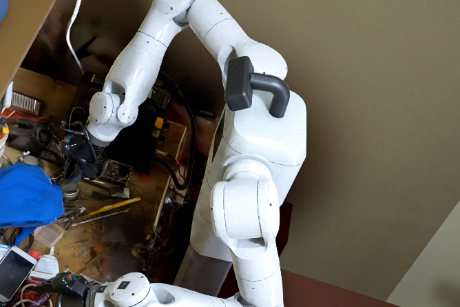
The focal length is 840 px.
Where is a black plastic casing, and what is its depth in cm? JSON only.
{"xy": [34, 137], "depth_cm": 225.6}
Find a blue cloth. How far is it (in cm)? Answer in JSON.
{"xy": [21, 205], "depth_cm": 202.5}
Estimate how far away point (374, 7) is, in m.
2.363
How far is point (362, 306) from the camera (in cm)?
318.4
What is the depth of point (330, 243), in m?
3.061
